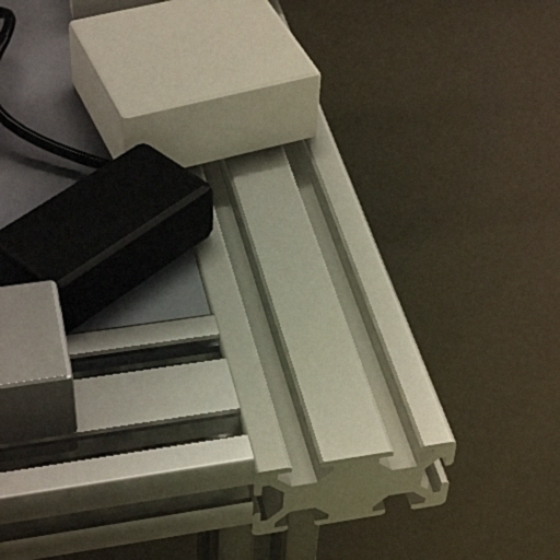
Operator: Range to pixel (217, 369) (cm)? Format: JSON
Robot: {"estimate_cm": 44.3}
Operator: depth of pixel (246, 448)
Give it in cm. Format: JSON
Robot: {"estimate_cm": 42.2}
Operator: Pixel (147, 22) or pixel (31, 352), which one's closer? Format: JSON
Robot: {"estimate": "pixel (31, 352)"}
